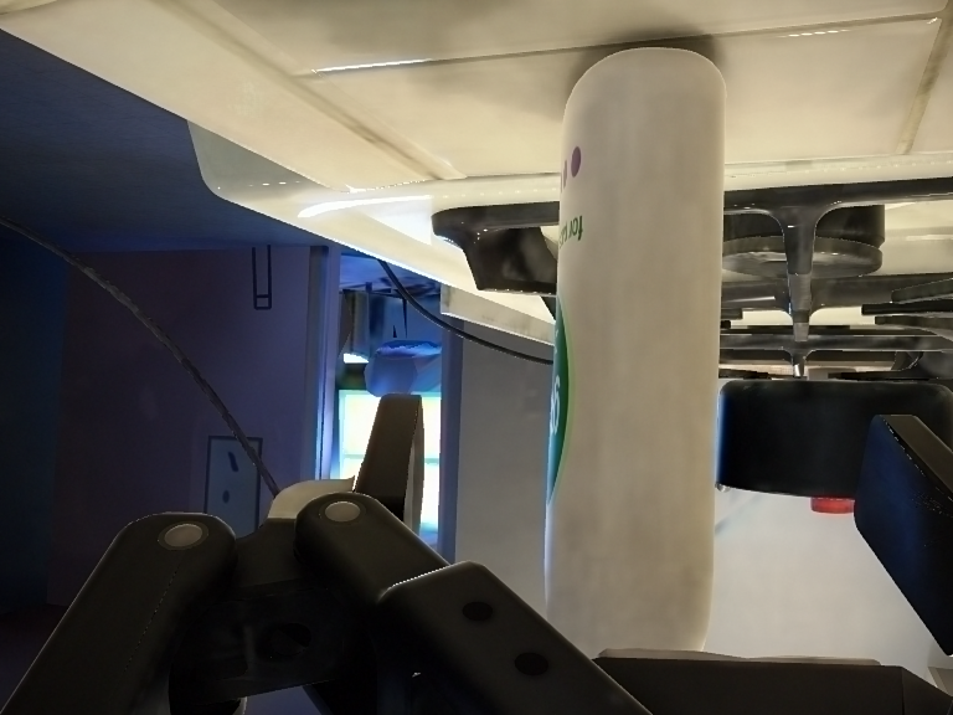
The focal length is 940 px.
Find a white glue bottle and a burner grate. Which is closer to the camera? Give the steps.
White glue bottle: pixel (654, 133), depth ≈ 14.7 cm
Burner grate: pixel (802, 212), depth ≈ 27.1 cm
Compare the depths: 14.7 < 27.1
Closer to the camera: white glue bottle
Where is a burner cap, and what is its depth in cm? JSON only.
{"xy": [861, 256], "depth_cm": 36.2}
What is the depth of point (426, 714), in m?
0.10
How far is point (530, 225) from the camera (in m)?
0.30
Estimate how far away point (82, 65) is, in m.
0.17
